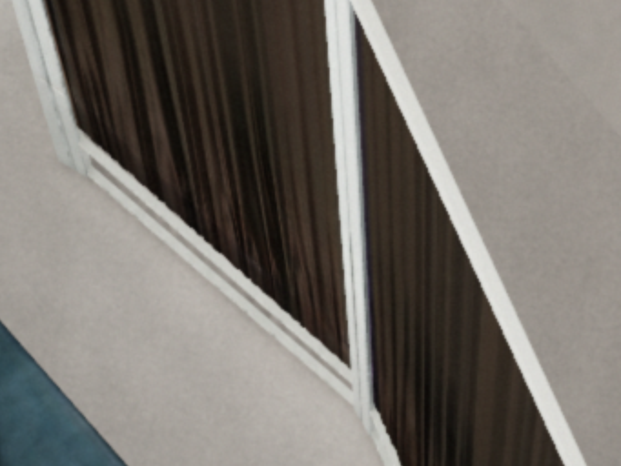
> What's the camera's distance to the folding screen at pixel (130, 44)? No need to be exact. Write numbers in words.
Four hundred thirty-four centimetres
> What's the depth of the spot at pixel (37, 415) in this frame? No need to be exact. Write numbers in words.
Four hundred thirty-one centimetres
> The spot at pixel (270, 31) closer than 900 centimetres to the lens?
Yes
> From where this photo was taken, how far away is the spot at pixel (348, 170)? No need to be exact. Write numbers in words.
Three hundred ninety-five centimetres
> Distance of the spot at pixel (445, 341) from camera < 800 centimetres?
Yes
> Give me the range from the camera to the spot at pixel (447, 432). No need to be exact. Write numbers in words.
Four hundred thirteen centimetres
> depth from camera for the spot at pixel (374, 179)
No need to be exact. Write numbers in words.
Three hundred eighty-four centimetres
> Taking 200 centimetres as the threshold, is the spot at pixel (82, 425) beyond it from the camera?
Yes
